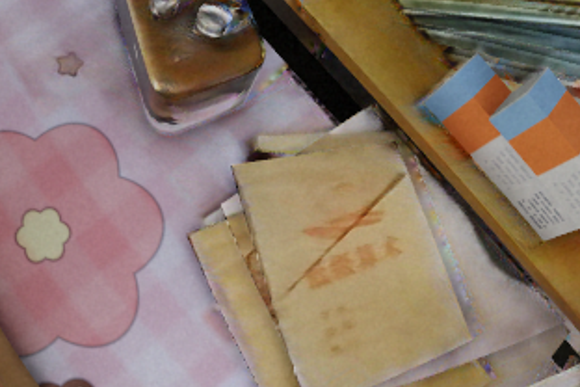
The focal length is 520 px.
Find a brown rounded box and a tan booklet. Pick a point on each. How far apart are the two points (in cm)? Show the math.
Brown rounded box: pixel (205, 19), depth: about 29.9 cm
Tan booklet: pixel (387, 300), depth: about 32.5 cm
Offset in the image plane: about 20.9 cm
Depth offset = 32.5 - 29.9 = 2.6 cm
Total distance = sqrt(offset in the image plane^2 + depth offset^2) = sqrt(20.9^2 + 2.6^2) = 21.1 cm
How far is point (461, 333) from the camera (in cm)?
33.5
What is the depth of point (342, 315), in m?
0.31
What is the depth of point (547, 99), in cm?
30.2
